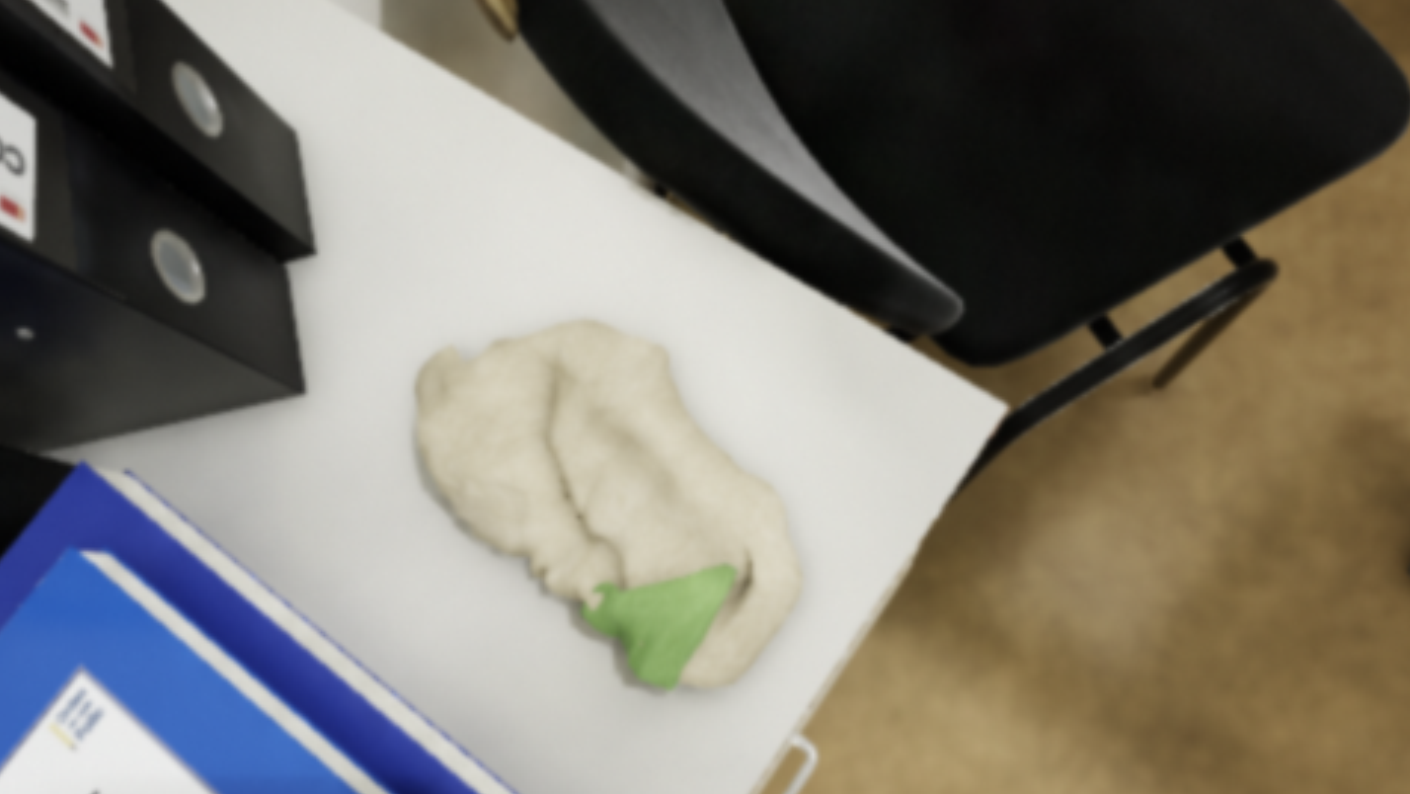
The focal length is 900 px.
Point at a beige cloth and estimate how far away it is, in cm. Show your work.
Location: (638, 508)
Edges: (491, 343), (747, 669)
Apparent size = √((747 − 491)² + (669 − 343)²) = 415 px
Actual size ≈ 19.1 cm
Depth = focal length × actual size ÷ apparent size = 900 × 19.1 ÷ 415 = 41.4 cm
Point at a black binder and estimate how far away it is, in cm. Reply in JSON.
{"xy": [152, 102], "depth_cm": 35.6}
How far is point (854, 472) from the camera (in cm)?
40.3
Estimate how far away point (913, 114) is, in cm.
72.6
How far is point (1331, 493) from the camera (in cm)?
104.5
